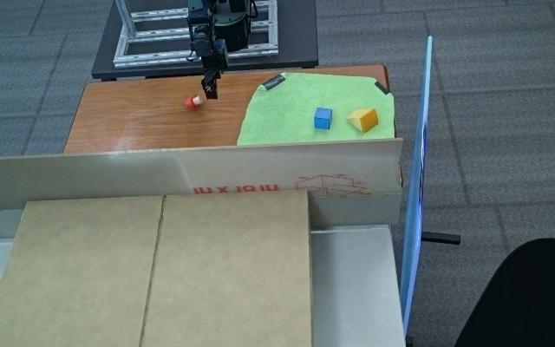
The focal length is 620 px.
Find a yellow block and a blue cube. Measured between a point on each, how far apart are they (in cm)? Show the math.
Yellow block: pixel (366, 115), depth ≈ 116.5 cm
Blue cube: pixel (322, 120), depth ≈ 117.7 cm
Difference in the image plane ≈ 8.2 cm
Depth difference = 117.7 − 116.5 = 1.2 cm
Straight-line distance = √(difference in the image plane² + depth difference²) = √(8.2² + 1.2²) = 8.3 cm
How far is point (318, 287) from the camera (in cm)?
110.5
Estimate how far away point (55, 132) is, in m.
2.271
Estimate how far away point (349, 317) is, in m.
1.062
